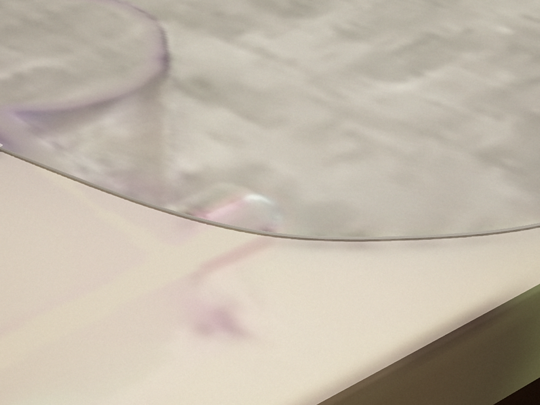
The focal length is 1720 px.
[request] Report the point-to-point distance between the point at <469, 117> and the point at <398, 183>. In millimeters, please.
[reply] About 48 mm.
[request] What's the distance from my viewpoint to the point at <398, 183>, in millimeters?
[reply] The point at <398, 183> sits about 492 mm away.
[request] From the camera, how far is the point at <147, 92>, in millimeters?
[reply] Maybe 540 mm.
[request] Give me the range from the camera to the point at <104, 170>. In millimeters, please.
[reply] Approximately 497 mm.
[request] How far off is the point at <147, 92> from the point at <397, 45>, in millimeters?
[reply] Approximately 89 mm.
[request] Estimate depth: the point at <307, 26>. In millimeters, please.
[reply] The camera is 584 mm from the point at <307, 26>.
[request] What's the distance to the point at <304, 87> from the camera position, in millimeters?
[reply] Roughly 544 mm.
